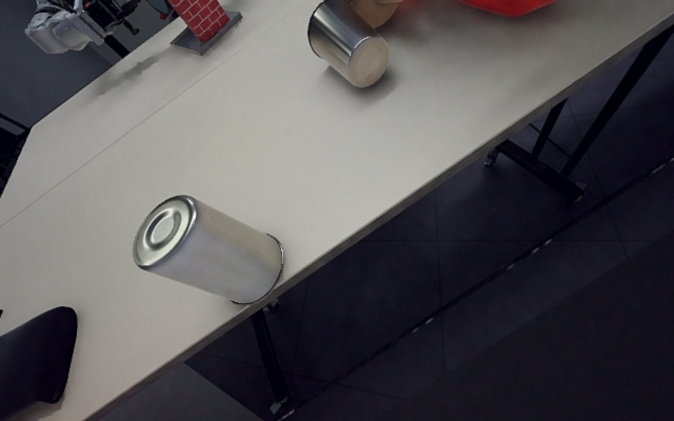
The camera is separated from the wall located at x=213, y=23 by 18.1 inches.
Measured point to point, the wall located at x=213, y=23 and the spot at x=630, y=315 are 47.0 inches apart.
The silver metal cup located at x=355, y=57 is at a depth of 9.1 inches.
